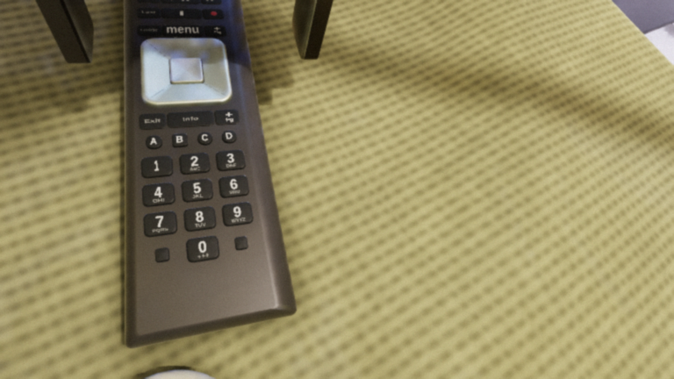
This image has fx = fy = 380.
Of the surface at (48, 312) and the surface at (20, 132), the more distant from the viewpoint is the surface at (20, 132).
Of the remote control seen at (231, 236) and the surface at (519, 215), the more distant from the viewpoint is the surface at (519, 215).
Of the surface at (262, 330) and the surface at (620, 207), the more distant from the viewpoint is the surface at (620, 207).
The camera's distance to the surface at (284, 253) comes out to 14.2 cm.
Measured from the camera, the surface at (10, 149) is 15.1 cm away.
